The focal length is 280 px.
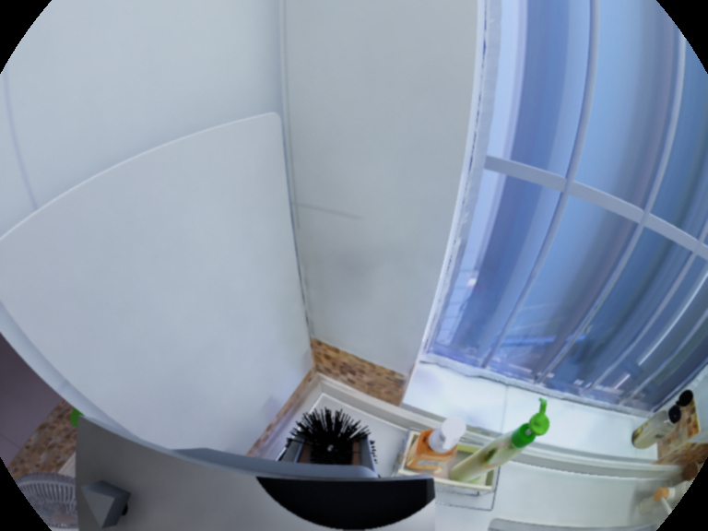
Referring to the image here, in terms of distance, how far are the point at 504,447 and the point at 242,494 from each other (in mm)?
452

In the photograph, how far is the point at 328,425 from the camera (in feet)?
0.31

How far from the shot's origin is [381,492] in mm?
13

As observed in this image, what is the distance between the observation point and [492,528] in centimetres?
47.1

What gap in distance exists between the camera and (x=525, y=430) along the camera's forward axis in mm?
287

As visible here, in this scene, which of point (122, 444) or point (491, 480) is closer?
point (122, 444)

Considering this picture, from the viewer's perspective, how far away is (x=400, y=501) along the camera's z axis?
0.01 metres

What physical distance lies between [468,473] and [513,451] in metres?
0.11

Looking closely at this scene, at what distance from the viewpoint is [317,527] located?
1.0 centimetres

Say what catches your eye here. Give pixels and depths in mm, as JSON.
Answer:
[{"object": "green dish soap bottle", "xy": [482, 466], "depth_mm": 317}, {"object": "black bottle brush", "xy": [327, 444], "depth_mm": 89}, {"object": "orange pump bottle", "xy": [418, 456], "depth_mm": 385}]

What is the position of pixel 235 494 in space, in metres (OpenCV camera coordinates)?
(-0.007, 0.013, 0.011)

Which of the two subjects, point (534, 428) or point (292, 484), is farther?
point (534, 428)

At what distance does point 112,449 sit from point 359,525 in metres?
0.02

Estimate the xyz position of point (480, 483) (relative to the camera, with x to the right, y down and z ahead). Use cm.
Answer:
(26.1, 44.9, 40.5)

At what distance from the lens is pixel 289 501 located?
0.01 meters

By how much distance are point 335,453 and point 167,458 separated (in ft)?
0.30

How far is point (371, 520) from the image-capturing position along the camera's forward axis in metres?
0.01

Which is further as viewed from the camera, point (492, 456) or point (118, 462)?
point (492, 456)
